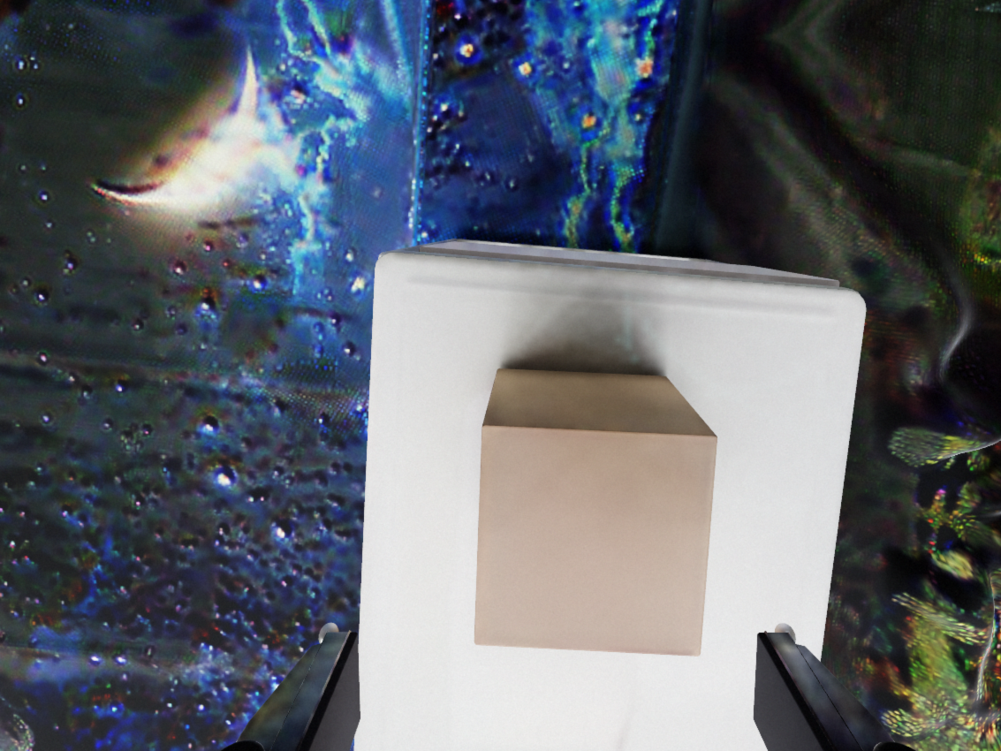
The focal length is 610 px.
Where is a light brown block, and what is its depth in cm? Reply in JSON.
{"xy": [640, 511], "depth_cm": 15.3}
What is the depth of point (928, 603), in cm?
39.8
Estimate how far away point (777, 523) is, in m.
0.216
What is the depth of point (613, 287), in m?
0.207
